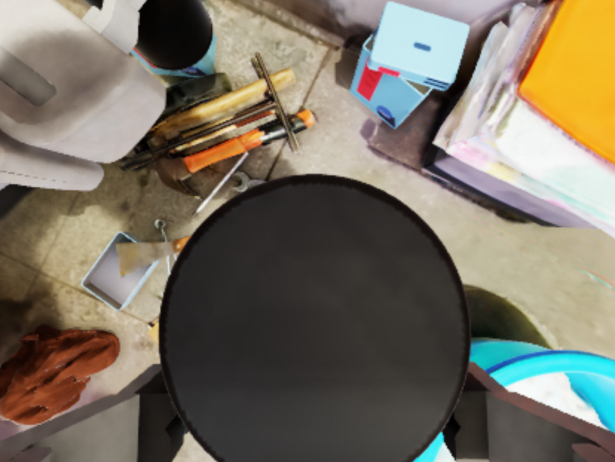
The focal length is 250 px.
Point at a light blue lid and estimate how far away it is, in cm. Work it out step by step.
Position in the image: (425, 52)
Edge pixels: (375, 33), (460, 59)
Apparent span = √((460 - 375)² + (59 - 33)²) = 89 px
Actual span ≈ 11.5 cm
Distance from the camera = focal length · actual span / apparent span = 250 · 11.5 / 89 = 32.3 cm
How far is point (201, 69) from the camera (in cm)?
43.1
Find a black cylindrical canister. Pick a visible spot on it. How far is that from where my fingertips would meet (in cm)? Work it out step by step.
Where the fingertips would meet: at (313, 381), depth ≈ 8.2 cm
Black cylindrical canister: at (354, 315), depth ≈ 6.2 cm
Forward = object depth - fingertip depth = 6.2 - 8.2 = -2.0 cm
Right of the fingertips ≈ 1.0 cm
Down from the fingertips ≈ -3.1 cm
Total distance = √(forward² + right² + down²) = √((-2.0)² + 1.0² + (-3.1)²) = 3.8 cm
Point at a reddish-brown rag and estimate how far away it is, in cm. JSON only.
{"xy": [49, 375], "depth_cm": 41.4}
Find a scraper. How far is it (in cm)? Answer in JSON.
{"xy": [140, 257], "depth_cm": 42.9}
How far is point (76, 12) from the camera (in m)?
0.460
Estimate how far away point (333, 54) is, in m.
0.461
